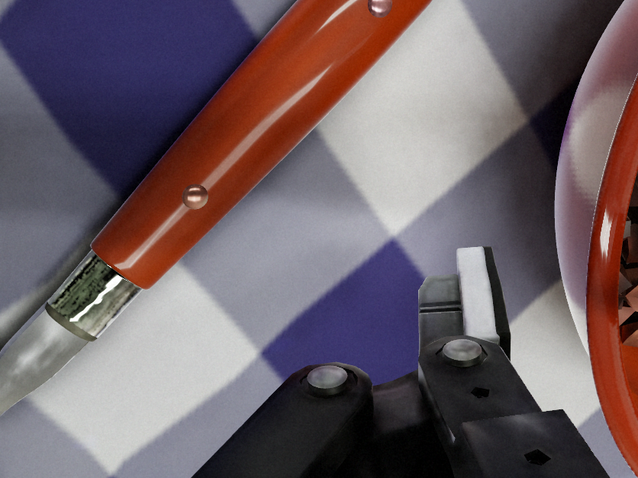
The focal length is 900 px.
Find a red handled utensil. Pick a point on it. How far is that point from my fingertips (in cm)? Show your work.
Where the fingertips would meet: pixel (583, 290), depth ≈ 16.8 cm
Red handled utensil: pixel (198, 166), depth ≈ 16.9 cm
Forward = object depth - fingertip depth = 16.9 - 16.8 = 0.1 cm
Right of the fingertips ≈ -7.2 cm
Down from the fingertips ≈ -2.3 cm
Distance = √(forward² + right² + down²) = √(0.1² + (-7.2)² + (-2.3)²) = 7.6 cm
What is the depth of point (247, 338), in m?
0.197
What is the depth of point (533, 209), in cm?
21.8
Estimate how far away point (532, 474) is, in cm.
9.1
